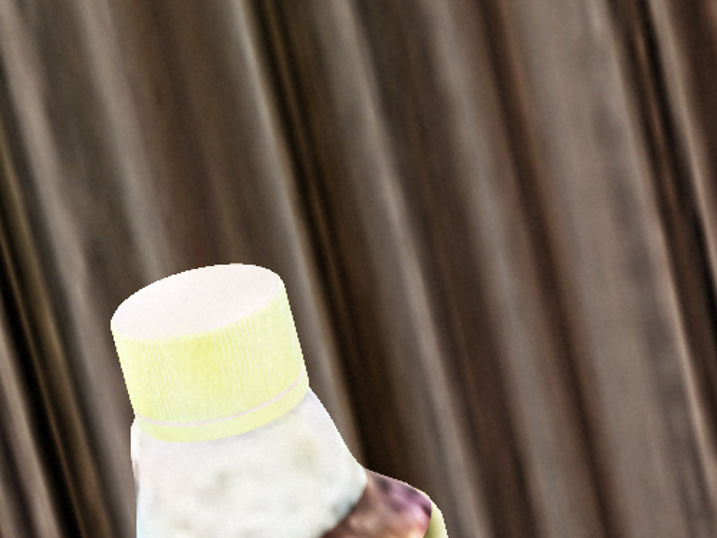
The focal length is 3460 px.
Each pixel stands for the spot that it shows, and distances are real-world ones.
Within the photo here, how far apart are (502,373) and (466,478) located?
0.040 meters

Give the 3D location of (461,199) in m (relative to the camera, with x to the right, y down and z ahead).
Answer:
(0.032, -0.022, 1.086)

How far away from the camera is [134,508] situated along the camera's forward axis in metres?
1.151

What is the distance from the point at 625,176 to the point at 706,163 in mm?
26

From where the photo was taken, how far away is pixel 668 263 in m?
1.083

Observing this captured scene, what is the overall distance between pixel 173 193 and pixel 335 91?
65 mm

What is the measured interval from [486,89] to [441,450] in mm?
127

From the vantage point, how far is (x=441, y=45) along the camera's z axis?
1.068 meters

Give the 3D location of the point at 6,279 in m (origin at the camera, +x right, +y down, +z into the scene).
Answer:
(-0.115, 0.004, 1.126)

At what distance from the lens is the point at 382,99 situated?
3.532 feet

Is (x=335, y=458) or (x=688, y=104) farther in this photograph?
(x=688, y=104)

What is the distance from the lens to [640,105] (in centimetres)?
106.3

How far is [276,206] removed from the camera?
1.097 meters

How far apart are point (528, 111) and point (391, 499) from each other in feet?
1.608

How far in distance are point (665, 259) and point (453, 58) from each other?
9.2 centimetres

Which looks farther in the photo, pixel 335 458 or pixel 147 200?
pixel 147 200

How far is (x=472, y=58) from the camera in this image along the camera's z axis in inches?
41.98

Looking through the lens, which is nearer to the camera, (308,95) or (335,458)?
(335,458)

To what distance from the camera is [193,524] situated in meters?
0.573

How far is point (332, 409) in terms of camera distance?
3.684ft

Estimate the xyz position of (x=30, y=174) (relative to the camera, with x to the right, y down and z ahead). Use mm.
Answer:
(-105, -30, 1108)
